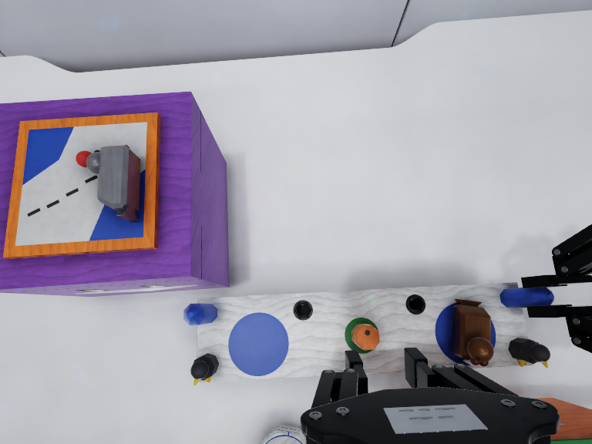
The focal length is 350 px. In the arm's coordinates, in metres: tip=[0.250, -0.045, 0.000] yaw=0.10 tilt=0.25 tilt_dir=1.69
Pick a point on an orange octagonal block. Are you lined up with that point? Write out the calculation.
Orange octagonal block: pixel (371, 338)
Spot straight below the gripper: (364, 352)
Gap right in the image ≈ 0.002 m
Gap up in the image ≈ 0.012 m
Image right, in the arm's axes = (cos(yaw), sin(yaw)) = (cos(0.10), sin(0.10)) = (0.995, 0.100)
Image up, in the arm's axes = (-sin(yaw), cos(yaw)) = (-0.100, 0.995)
Move = gap right × image right + gap up × image up = 0.002 × (0.995, 0.100) + 0.012 × (-0.100, 0.995) = (0.001, 0.012) m
Target = tip + move = (0.250, -0.045) + (0.001, 0.012) = (0.251, -0.033) m
Distance to move = √(0.001² + 0.012²) = 0.012 m
Lined up (within 0.02 m)? 0.012 < 0.02, so yes
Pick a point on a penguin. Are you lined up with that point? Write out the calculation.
Penguin: pixel (519, 353)
Spot straight below the gripper: (364, 352)
Gap right in the image ≈ 0.100 m
Gap up in the image ≈ -0.003 m
Image right, in the arm's axes = (cos(yaw), sin(yaw)) = (cos(0.10), sin(0.10)) = (0.995, 0.100)
Image up, in the arm's axes = (-sin(yaw), cos(yaw)) = (-0.100, 0.995)
Move = gap right × image right + gap up × image up = 0.100 × (0.995, 0.100) + (-0.003) × (-0.100, 0.995) = (0.100, 0.007) m
Target = tip + move = (0.250, -0.045) + (0.100, 0.007) = (0.350, -0.038) m
Distance to move = √(0.100² + 0.007²) = 0.100 m
Lined up (within 0.02 m)? 0.100 ≥ 0.02, so no
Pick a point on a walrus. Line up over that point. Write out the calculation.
Walrus: pixel (472, 321)
Spot straight below the gripper: (364, 352)
Gap right in the image ≈ 0.071 m
Gap up in the image ≈ 0.018 m
Image right, in the arm's axes = (cos(yaw), sin(yaw)) = (cos(0.10), sin(0.10)) = (0.995, 0.100)
Image up, in the arm's axes = (-sin(yaw), cos(yaw)) = (-0.100, 0.995)
Move = gap right × image right + gap up × image up = 0.071 × (0.995, 0.100) + 0.018 × (-0.100, 0.995) = (0.069, 0.025) m
Target = tip + move = (0.250, -0.045) + (0.069, 0.025) = (0.319, -0.020) m
Distance to move = √(0.069² + 0.025²) = 0.073 m
Lined up before moving (within 0.02 m)? 0.073 ≥ 0.02, so no
